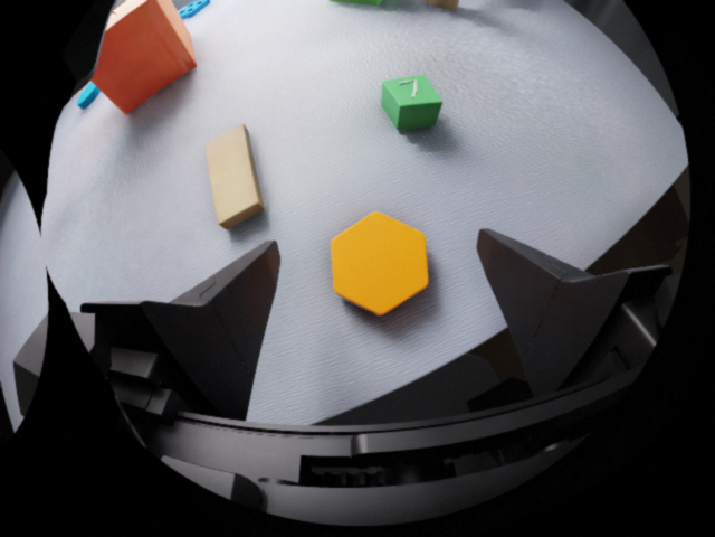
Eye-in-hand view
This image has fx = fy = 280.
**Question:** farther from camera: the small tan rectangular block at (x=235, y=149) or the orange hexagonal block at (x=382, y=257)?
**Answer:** small tan rectangular block

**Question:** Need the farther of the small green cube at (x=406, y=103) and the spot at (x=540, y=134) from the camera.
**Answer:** spot at (x=540, y=134)

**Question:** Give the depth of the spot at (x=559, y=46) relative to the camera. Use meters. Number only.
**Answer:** 0.188

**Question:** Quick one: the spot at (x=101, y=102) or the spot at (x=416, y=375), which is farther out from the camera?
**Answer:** spot at (x=101, y=102)

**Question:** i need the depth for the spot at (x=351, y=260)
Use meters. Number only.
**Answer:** 0.134

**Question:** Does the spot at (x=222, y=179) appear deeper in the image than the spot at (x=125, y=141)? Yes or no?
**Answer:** no

